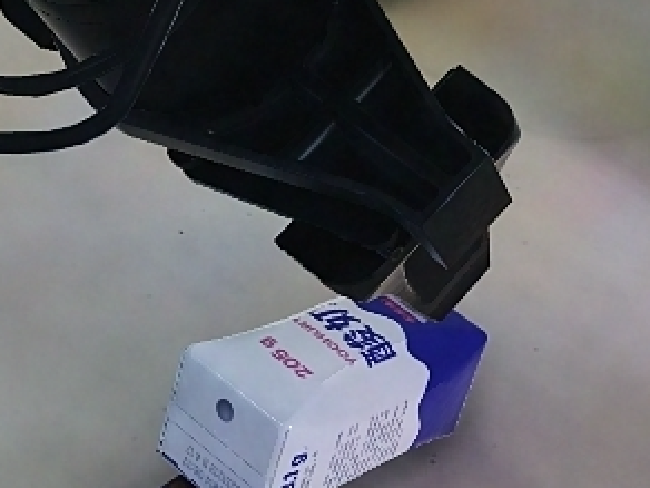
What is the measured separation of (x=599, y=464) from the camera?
21.54 inches

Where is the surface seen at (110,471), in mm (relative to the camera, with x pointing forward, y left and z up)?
(552, 73, -77)

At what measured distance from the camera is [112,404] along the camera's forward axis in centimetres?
57.1

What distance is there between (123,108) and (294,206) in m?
0.078

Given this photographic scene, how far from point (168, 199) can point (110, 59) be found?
1.145 ft

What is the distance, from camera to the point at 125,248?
62.0cm

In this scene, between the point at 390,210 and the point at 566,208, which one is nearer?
the point at 390,210

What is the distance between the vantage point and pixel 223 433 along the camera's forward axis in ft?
1.586

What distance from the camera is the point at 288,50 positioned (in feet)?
1.108

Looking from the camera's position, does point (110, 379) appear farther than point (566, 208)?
No

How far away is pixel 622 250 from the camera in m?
0.612

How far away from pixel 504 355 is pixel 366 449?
0.096 m

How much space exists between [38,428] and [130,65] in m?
0.319

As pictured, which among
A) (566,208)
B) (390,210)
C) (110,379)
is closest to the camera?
(390,210)

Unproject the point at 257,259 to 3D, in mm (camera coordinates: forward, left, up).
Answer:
(615, 26, -6)

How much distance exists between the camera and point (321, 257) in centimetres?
33.8

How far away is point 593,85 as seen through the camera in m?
0.675

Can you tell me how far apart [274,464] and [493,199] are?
0.176 meters

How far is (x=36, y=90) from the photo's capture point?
0.280 metres

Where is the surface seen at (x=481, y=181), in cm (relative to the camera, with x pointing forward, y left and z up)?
(31.3, -3.0, 1.2)

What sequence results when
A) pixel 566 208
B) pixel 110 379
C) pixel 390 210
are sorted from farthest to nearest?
pixel 566 208, pixel 110 379, pixel 390 210
